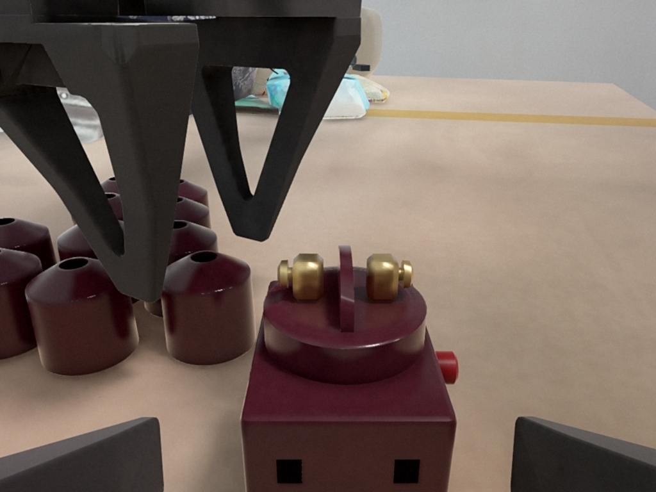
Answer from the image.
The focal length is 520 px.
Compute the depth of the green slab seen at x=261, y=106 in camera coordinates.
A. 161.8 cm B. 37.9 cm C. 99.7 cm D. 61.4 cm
D. 61.4 cm
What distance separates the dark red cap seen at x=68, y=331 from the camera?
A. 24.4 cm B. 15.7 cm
B. 15.7 cm
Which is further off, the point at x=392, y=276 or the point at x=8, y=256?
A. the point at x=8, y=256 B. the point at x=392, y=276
A. the point at x=8, y=256
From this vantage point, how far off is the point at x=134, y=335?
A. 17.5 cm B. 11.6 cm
A. 17.5 cm
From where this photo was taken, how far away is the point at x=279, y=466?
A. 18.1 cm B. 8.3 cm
B. 8.3 cm
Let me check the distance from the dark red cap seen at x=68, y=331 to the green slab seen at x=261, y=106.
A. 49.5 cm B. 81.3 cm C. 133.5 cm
A. 49.5 cm
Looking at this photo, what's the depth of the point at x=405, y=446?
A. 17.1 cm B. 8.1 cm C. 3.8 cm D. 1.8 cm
B. 8.1 cm
